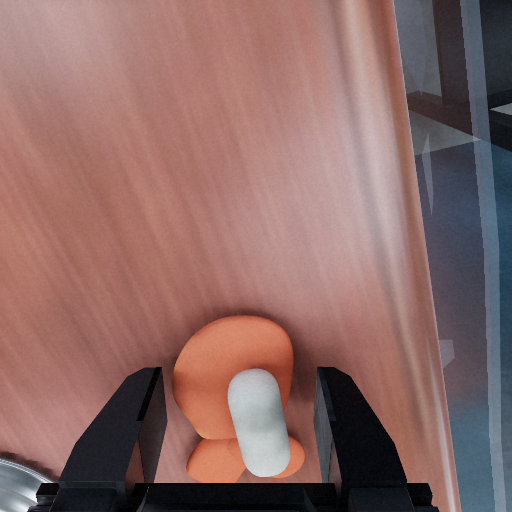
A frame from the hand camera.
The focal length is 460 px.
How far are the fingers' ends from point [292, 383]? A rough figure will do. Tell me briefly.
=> It measures 2 cm.
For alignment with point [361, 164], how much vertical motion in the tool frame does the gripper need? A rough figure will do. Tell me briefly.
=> Estimate: 8 cm up.
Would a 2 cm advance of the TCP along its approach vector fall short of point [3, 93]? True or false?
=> False
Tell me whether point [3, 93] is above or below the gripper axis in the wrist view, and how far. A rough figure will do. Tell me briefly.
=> Nudge it 10 cm up.
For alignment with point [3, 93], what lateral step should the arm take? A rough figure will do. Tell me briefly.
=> Approximately 6 cm left.
